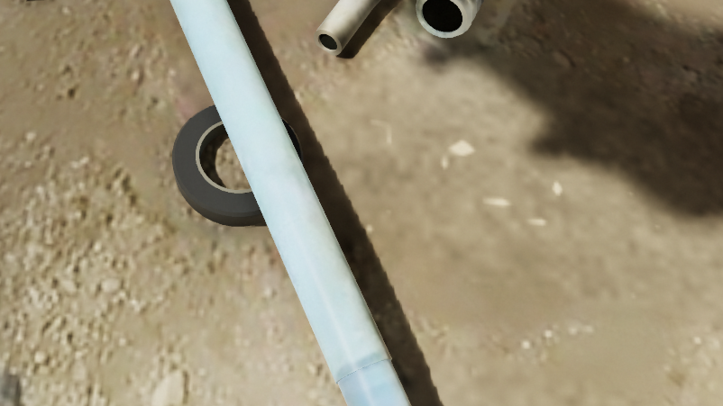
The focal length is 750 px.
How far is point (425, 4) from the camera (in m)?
0.450
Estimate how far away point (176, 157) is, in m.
0.399
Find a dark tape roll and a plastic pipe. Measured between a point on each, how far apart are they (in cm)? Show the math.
Dark tape roll: at (198, 128), depth: about 40.7 cm
Plastic pipe: at (371, 372), depth: about 34.1 cm
Offset across the image: about 15.0 cm
Depth offset = 40.7 - 34.1 = 6.6 cm
Total distance = sqrt(offset across the image^2 + depth offset^2) = sqrt(15.0^2 + 6.6^2) = 16.4 cm
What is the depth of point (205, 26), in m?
0.398
